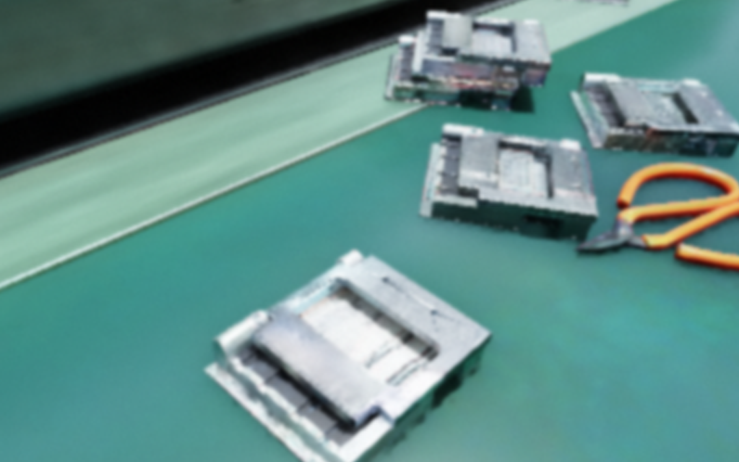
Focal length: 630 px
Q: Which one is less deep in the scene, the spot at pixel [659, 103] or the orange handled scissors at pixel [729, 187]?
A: the orange handled scissors at pixel [729, 187]
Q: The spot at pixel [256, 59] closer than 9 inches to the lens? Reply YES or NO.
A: NO
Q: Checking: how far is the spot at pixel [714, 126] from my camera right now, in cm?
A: roughly 40.3 centimetres
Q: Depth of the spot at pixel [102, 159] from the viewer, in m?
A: roughly 0.364 metres
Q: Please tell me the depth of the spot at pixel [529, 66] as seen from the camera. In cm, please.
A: roughly 42.0 centimetres
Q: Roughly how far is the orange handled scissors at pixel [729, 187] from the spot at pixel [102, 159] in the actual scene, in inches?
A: roughly 14.1 inches
